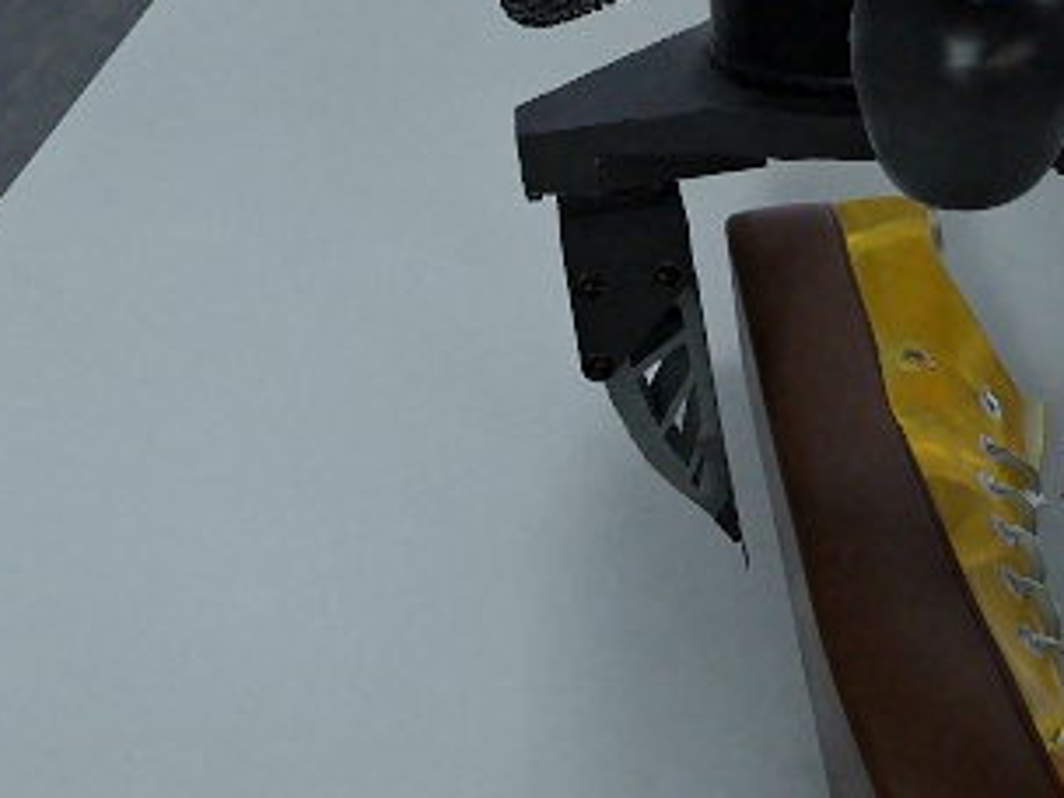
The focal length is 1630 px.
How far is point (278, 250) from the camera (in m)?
0.556
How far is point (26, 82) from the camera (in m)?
1.871
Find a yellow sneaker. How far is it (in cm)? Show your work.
Position in the image: (925, 516)
Endpoints: (794, 627), (1046, 577)
Apparent size = √((1046 − 794)² + (627 − 577)²) = 257 px
Real size ≈ 6.0 cm
Distance from the camera = focal length × real size ÷ apparent size = 1630 × 6.0 ÷ 257 = 38.1 cm
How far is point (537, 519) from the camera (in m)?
0.474
